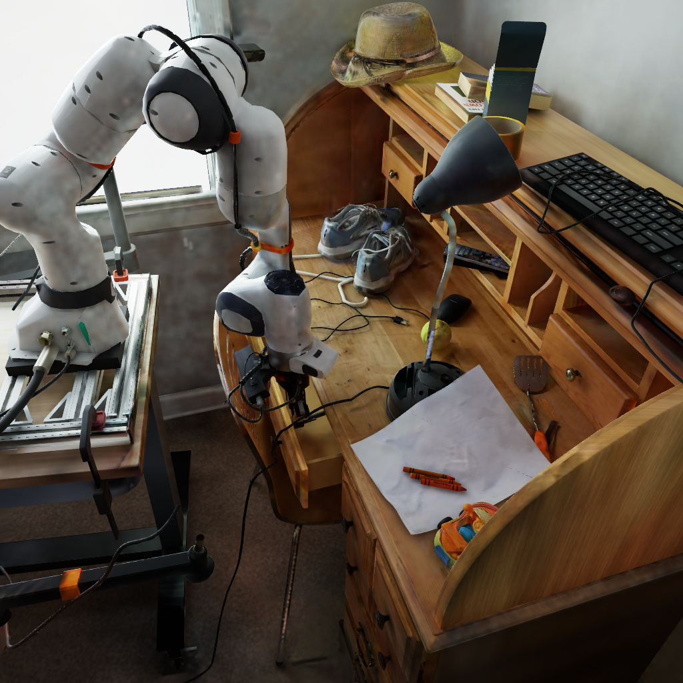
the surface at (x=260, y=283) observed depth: 1.104 m
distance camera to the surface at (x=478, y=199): 0.956 m
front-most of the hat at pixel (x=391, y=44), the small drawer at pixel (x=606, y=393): The small drawer
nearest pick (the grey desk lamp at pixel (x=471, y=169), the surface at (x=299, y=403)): The grey desk lamp at pixel (x=471, y=169)
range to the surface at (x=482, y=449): 1.093 m
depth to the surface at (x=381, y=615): 0.997 m
